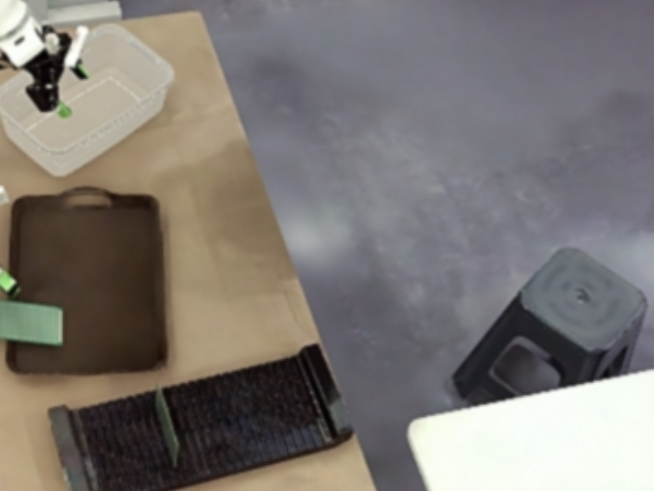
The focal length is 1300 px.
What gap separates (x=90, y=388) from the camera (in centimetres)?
223.2

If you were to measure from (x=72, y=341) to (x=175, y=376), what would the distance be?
0.193 metres

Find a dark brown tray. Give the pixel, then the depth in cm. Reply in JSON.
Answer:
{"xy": [59, 249], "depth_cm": 239.2}

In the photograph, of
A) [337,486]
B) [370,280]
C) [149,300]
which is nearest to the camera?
[337,486]

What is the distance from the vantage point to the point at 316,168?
375.9 cm

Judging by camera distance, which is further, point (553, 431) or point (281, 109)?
point (281, 109)

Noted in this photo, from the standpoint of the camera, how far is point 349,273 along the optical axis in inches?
139.82

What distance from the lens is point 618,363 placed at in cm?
330.5

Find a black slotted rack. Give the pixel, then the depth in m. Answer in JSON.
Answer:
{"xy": [316, 387], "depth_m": 2.244}

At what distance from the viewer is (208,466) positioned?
2146mm

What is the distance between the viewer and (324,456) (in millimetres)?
2216

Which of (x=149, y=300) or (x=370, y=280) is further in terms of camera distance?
(x=370, y=280)

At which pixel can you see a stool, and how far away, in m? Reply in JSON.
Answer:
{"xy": [588, 348], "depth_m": 2.977}

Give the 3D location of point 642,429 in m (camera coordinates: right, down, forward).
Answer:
(0.553, 0.322, 2.327)

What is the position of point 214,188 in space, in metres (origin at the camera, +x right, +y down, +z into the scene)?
(-0.221, -0.111, 2.530)

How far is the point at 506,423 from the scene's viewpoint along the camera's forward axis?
2.296m

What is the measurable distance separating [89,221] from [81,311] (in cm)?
20.4

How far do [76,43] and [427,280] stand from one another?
61.28 inches

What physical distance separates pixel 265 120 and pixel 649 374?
1.744m

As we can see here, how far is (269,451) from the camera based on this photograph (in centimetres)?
220.8

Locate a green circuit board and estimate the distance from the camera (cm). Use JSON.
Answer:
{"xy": [50, 320], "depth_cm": 229.0}
